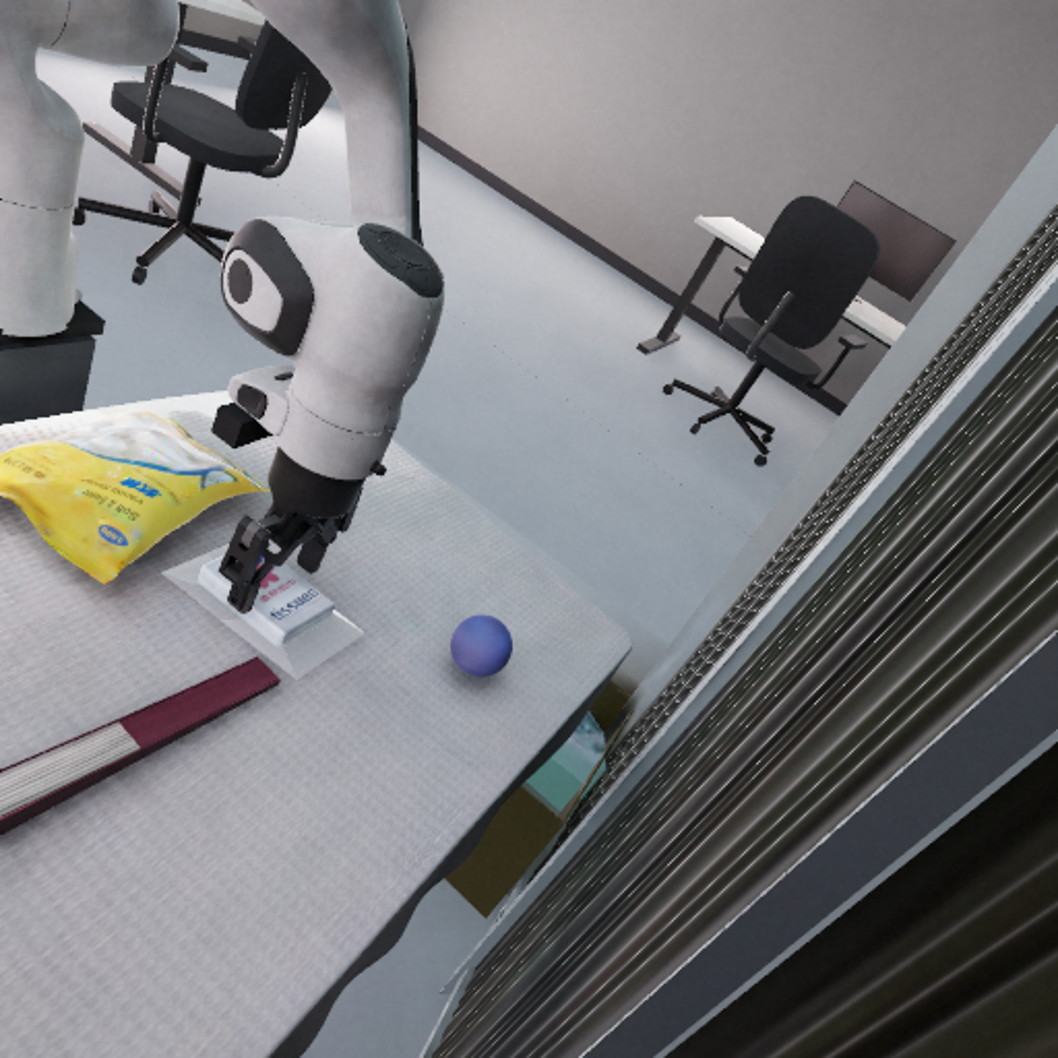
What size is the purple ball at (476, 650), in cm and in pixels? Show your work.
Actual size ≈ 6.0 cm
Endpoints: (458, 668), (503, 624)
Apparent size = √((503 − 458)² + (668 − 624)²) = 63 px
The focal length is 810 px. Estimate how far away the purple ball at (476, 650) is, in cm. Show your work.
Depth = focal length × actual size / apparent size = 810 × 6.0 / 63 = 77.1 cm
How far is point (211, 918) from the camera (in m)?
0.52
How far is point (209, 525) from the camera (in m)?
0.80
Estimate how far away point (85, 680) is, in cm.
61.3
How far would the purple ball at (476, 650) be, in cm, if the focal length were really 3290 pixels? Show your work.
Depth = focal length × actual size / apparent size = 3290 × 6.0 / 63 = 313.3 cm
